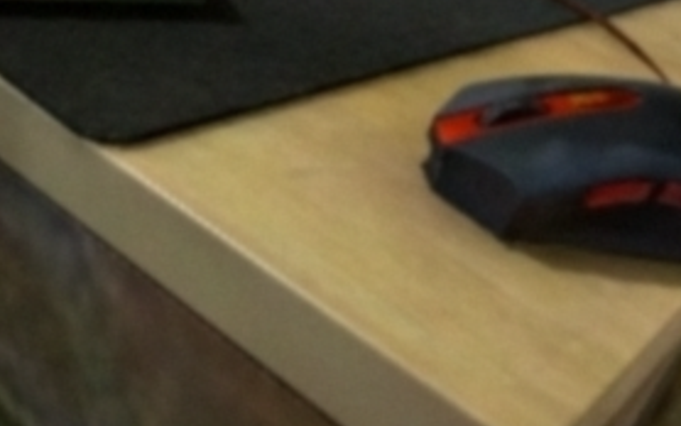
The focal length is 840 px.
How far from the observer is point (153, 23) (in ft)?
1.026

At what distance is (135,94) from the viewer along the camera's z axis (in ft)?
0.863

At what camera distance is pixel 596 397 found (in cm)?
19.3

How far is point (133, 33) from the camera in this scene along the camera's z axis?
302 mm

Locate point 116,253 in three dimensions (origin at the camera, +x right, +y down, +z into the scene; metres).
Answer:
(-0.067, 0.012, 0.251)

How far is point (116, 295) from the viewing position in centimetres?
25.6

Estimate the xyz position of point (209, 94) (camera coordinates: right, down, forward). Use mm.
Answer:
(-42, -38, 274)

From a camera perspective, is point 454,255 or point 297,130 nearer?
point 454,255

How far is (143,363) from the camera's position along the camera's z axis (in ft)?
0.850

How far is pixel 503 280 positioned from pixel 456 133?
0.049 meters

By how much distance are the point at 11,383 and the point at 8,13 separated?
142 millimetres

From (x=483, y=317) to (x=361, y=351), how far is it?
35 mm

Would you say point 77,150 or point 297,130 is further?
point 297,130

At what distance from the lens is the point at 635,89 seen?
25.4cm

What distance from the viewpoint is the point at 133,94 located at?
263mm

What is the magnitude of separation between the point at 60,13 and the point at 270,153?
0.106 metres
